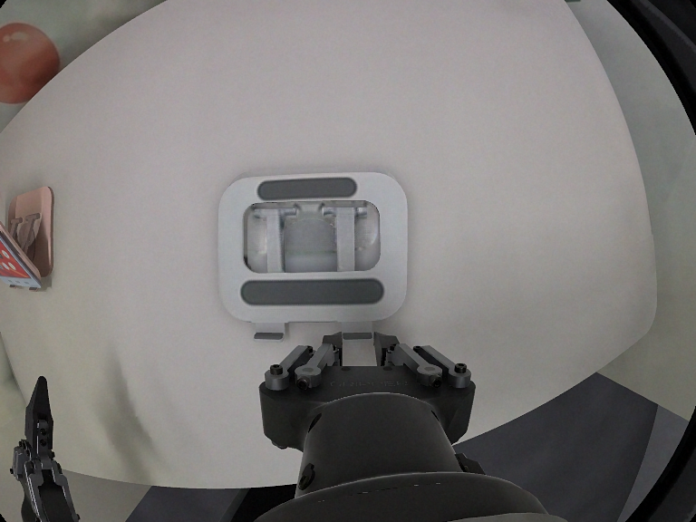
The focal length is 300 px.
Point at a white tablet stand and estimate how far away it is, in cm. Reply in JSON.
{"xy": [296, 230], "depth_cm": 23.6}
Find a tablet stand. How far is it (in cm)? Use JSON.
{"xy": [30, 246], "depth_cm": 22.9}
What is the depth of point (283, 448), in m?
0.113
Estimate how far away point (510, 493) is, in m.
0.033
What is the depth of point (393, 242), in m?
0.229
